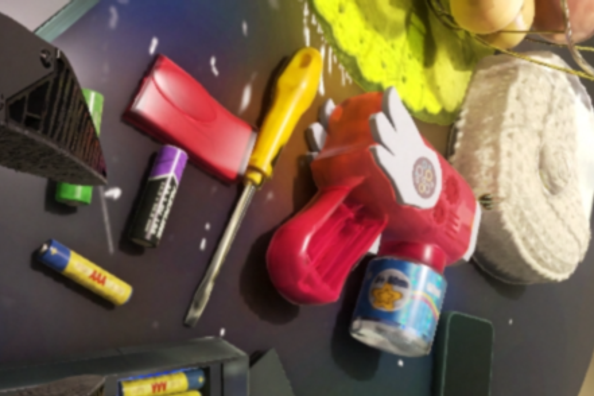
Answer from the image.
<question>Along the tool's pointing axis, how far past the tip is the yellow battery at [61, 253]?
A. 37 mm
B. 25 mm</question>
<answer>A</answer>
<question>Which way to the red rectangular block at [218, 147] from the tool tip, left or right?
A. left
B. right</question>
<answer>B</answer>
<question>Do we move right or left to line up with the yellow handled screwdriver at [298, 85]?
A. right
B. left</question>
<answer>A</answer>
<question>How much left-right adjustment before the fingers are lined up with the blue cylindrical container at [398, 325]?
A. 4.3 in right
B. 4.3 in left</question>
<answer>A</answer>
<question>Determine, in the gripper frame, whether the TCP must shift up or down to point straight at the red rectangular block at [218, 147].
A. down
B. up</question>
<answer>B</answer>
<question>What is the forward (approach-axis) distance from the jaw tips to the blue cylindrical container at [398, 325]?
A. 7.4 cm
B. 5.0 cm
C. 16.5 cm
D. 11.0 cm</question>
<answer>C</answer>
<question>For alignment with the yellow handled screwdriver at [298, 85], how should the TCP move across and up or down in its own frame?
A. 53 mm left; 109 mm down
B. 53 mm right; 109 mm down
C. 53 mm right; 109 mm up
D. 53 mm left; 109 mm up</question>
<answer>C</answer>
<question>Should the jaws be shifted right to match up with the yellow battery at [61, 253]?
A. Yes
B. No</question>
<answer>B</answer>
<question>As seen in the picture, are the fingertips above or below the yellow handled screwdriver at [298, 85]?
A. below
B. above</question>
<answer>A</answer>
